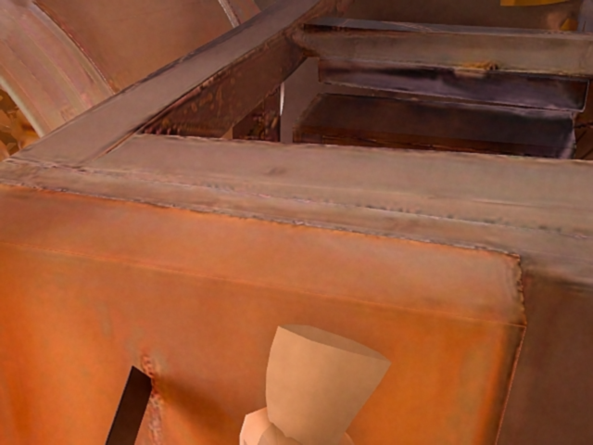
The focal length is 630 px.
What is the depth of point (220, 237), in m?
0.13
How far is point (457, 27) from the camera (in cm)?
38.8
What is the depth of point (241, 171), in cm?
17.6
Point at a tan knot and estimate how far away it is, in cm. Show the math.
Location: (326, 391)
Edge pixels: (265, 381), (356, 414)
Size in pixels = √((356 − 265)² + (414 − 381)²) = 97 px
Real size ≈ 1.6 cm
Distance = focal length × real size / size in pixels = 630 × 1.6 / 97 = 10.4 cm
